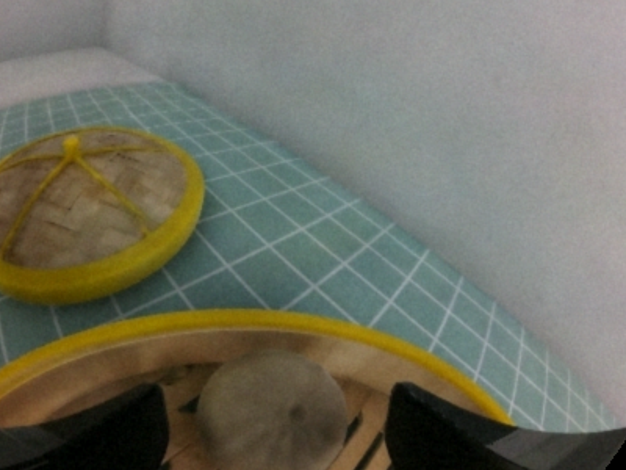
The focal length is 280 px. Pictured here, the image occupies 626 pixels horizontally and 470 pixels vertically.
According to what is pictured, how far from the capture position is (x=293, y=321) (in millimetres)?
94

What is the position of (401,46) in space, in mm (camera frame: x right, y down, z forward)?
(93, -182, 227)

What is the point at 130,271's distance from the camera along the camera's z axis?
5.38 inches

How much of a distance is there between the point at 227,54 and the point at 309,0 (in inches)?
6.59

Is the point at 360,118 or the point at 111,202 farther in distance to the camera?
the point at 360,118

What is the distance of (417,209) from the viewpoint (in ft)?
0.94

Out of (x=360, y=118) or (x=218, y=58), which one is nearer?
(x=360, y=118)

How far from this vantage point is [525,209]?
0.21 meters

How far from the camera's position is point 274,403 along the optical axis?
0.224 ft

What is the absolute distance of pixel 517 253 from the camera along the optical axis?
231 mm

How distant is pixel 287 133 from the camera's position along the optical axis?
0.35 metres

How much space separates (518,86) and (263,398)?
28.1 centimetres

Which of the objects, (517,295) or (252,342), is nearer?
(252,342)

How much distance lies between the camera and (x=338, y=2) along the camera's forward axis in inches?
9.41

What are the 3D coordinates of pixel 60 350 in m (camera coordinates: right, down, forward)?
(-0.070, 0.035, 0.053)

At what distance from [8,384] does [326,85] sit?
0.35 meters

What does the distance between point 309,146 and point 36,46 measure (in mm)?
1174
